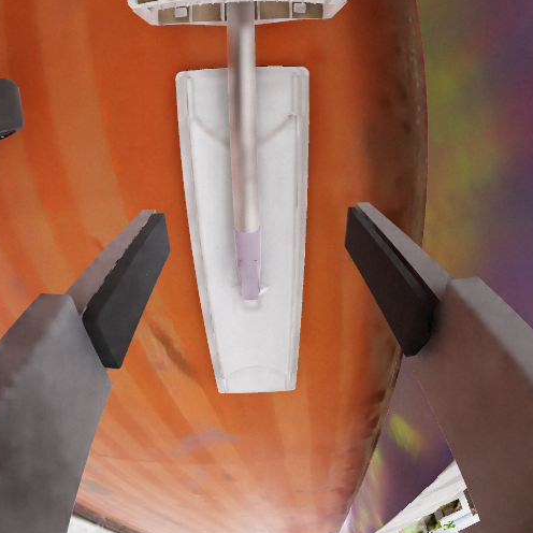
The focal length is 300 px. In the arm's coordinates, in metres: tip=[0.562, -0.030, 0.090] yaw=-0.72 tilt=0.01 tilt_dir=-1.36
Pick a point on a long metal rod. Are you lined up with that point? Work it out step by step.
Long metal rod: at (243, 235)
Where the gripper would land: (251, 142)
Offset right in the image ≈ -0.010 m
Offset up in the image ≈ -0.080 m
Image right, in the arm's axes = (cos(yaw), sin(yaw)) = (cos(-0.72), sin(-0.72)) = (0.752, -0.659)
Image up, in the arm's axes = (-sin(yaw), cos(yaw)) = (0.659, 0.752)
Move = offset right × image right + offset up × image up = -0.010 × (0.752, -0.659) + (-0.080) × (0.659, 0.752) = (-0.060, -0.054) m
Target = tip + move = (0.562, -0.030) + (-0.060, -0.054) = (0.502, -0.084) m
Length of the move = √((-0.060)² + (-0.054)²) = 0.081 m
Lined up (within 0.02 m)? 0.081 ≥ 0.02, so no
